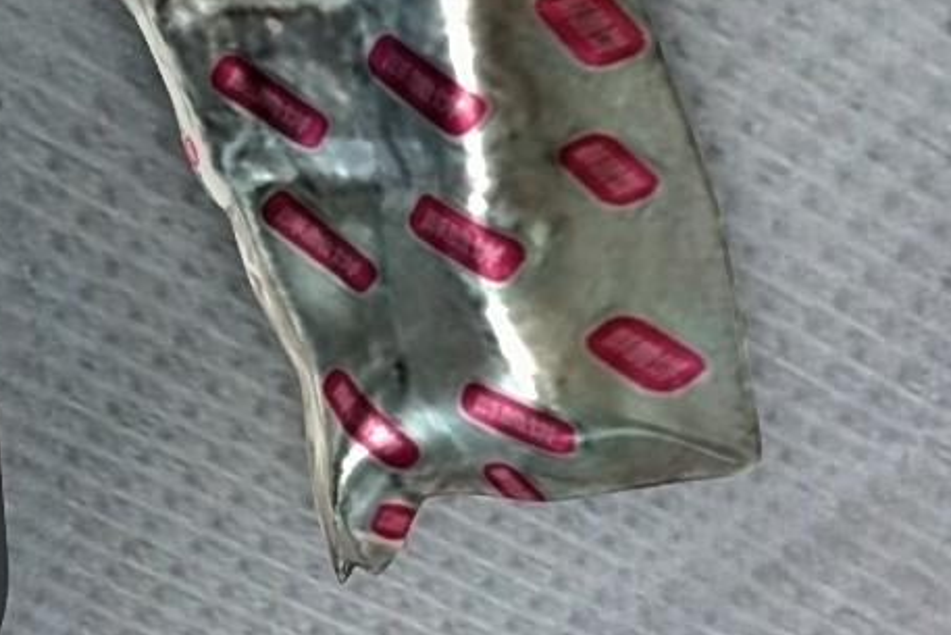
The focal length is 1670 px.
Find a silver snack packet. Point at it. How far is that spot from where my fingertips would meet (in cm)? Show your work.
Where the fingertips would meet: pixel (489, 475), depth: about 15.3 cm
Silver snack packet: pixel (404, 200), depth: about 29.8 cm
Forward = object depth - fingertip depth = 29.8 - 15.3 = 14.5 cm
Right of the fingertips: about -1.9 cm
Down from the fingertips: about -2.6 cm
Total distance = sqrt(forward^2 + right^2 + down^2) = sqrt(14.5^2 + (-1.9)^2 + (-2.6)^2) = 14.9 cm
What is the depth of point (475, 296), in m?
0.298
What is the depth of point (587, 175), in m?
0.298
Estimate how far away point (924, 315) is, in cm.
34.6
